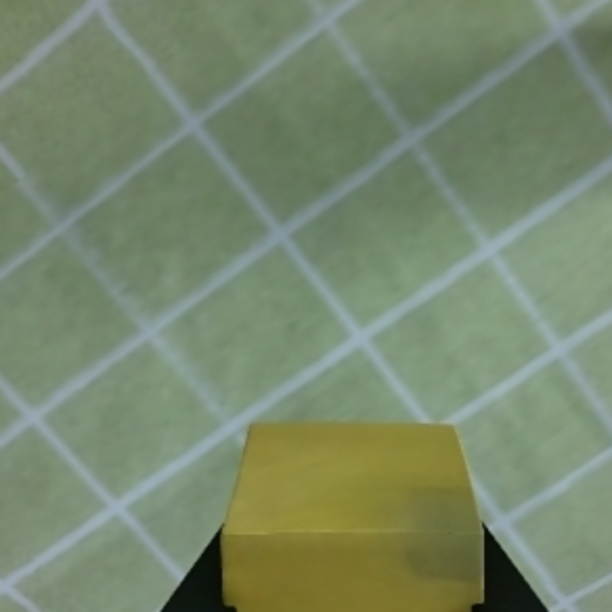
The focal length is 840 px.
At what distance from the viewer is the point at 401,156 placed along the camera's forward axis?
0.768ft

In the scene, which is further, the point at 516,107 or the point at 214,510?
the point at 214,510

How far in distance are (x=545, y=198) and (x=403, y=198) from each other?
0.133 feet

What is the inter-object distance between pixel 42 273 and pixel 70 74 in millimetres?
57

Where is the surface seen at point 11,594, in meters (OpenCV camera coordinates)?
(-0.096, 0.094, 0.279)

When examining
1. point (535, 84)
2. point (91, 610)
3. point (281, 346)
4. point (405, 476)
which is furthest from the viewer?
point (91, 610)

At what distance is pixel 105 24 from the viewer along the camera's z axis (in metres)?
0.225

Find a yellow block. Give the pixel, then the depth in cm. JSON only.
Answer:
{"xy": [397, 543], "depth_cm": 10.7}

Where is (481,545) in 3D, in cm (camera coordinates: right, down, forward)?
(2.3, 3.1, 10.7)

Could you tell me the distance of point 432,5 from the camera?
0.223 m

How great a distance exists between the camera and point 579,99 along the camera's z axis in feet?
0.749

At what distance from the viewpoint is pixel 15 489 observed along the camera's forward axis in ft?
0.878

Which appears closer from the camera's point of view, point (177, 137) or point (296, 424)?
point (296, 424)

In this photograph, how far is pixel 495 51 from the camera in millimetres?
225

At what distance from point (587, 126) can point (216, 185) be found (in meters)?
0.105

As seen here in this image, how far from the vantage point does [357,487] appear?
117 mm

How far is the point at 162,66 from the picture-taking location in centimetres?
22.9

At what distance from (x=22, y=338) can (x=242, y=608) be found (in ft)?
0.537
